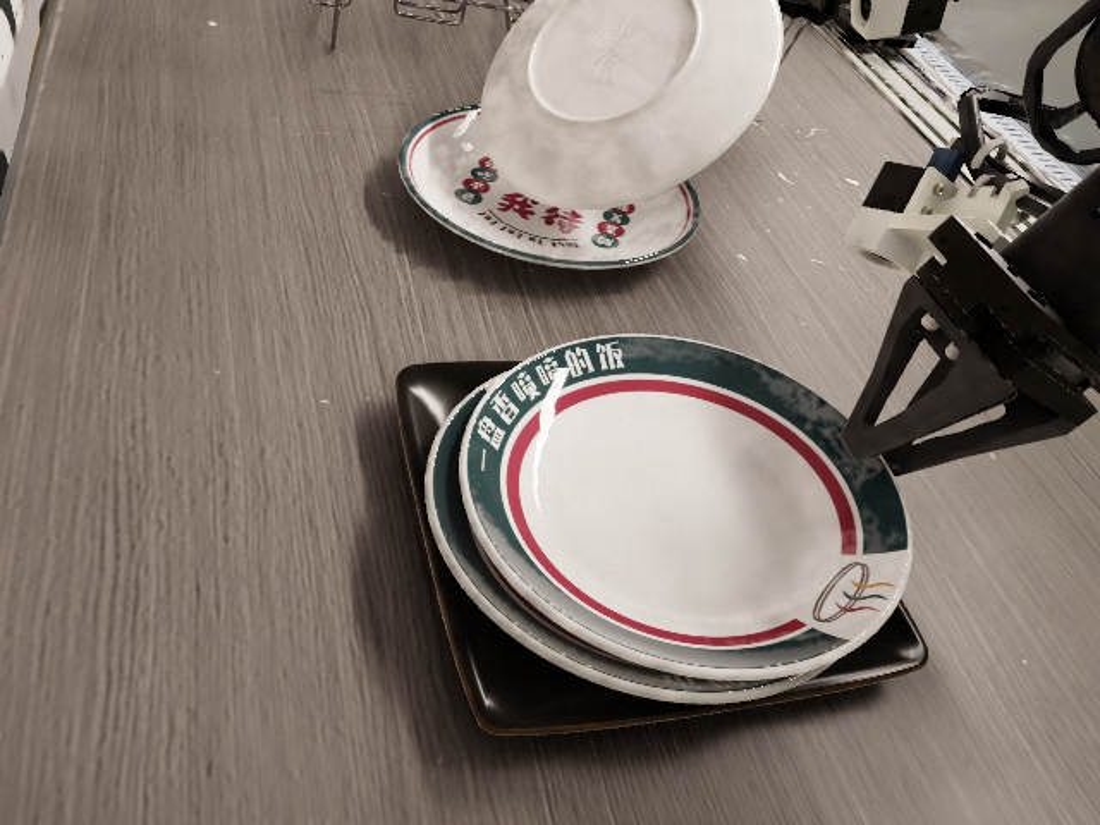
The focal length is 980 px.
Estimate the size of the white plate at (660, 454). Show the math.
Actual size ~ 19.9 cm
Edge pixels: (464, 433), (907, 581)
Apparent size = sqrt((907 - 464)**2 + (581 - 433)**2) = 467 px
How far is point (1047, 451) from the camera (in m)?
0.57
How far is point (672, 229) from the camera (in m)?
0.64
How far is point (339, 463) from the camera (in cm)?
45.7
